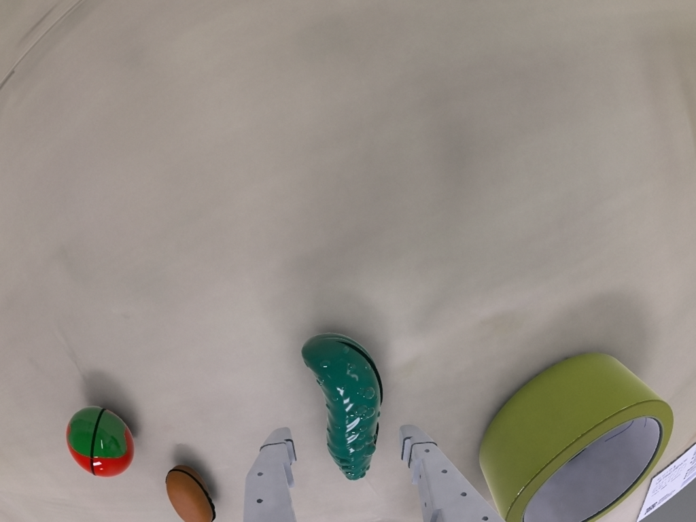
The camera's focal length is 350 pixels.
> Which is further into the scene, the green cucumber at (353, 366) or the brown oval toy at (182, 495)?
The brown oval toy
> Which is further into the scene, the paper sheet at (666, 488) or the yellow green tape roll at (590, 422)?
The paper sheet
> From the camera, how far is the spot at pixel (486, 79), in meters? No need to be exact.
0.11 meters
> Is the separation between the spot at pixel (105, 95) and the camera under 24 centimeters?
Yes
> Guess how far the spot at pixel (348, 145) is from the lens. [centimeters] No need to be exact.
12 centimeters
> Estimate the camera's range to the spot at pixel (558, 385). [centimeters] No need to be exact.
13 centimeters
